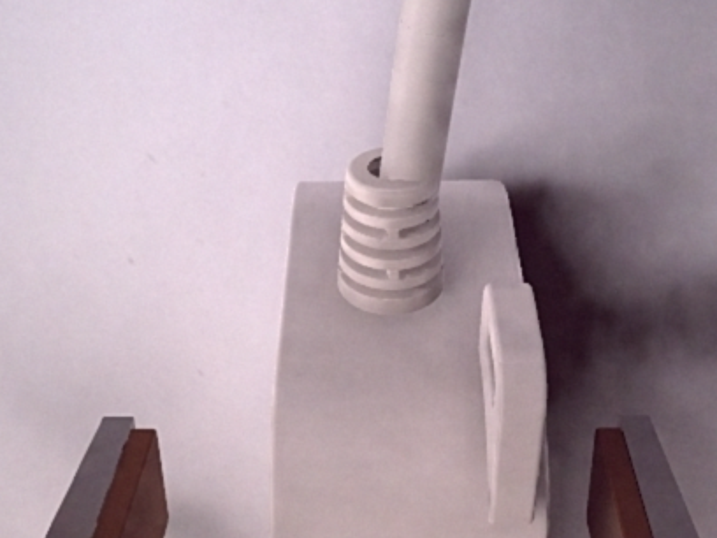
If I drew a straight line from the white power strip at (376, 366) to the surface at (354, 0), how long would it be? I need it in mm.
Roughly 69 mm.
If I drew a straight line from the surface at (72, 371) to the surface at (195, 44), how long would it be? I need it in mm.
Roughly 149 mm.
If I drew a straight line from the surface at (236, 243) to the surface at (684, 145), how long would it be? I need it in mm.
Roughly 110 mm.
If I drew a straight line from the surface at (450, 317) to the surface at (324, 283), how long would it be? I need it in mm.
Roughly 17 mm.
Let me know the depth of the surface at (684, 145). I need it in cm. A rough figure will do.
Its depth is about 14 cm.
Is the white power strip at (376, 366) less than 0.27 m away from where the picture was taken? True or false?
True
